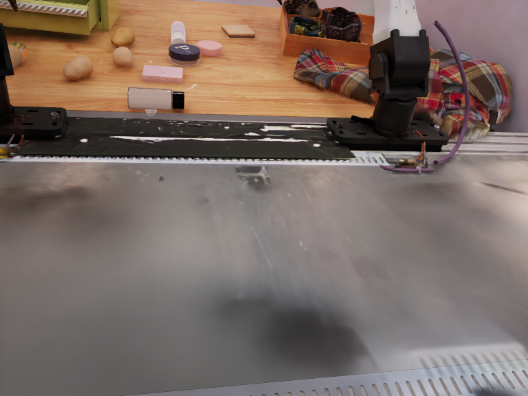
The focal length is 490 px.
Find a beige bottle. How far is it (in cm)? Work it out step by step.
Position in the image: (153, 104)
Opposite edges: (127, 101), (172, 103)
Apparent size = sqrt((172 - 127)^2 + (103 - 101)^2) = 45 px
Real size: about 7.1 cm
Distance = focal length * real size / apparent size = 490 * 7.1 / 45 = 77.3 cm
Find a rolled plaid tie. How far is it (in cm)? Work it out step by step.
Position in the image: (313, 29)
Opposite edges: (289, 23), (324, 28)
Apparent size = sqrt((324 - 289)^2 + (28 - 23)^2) = 35 px
Real size: about 7.9 cm
Distance = focal length * real size / apparent size = 490 * 7.9 / 35 = 110.6 cm
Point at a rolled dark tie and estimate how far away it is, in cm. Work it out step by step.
Position in the image: (344, 30)
Opposite edges: (326, 24), (362, 29)
Apparent size = sqrt((362 - 326)^2 + (29 - 24)^2) = 36 px
Real size: about 8.3 cm
Distance = focal length * real size / apparent size = 490 * 8.3 / 36 = 113.0 cm
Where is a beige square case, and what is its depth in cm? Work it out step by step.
Position in the image: (238, 33)
Opposite edges: (223, 31), (252, 31)
Apparent size = 252 - 223 = 29 px
Real size: about 7.1 cm
Distance = focal length * real size / apparent size = 490 * 7.1 / 29 = 120.0 cm
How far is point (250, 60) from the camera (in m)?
1.070
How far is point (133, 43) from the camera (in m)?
1.065
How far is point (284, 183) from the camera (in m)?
0.687
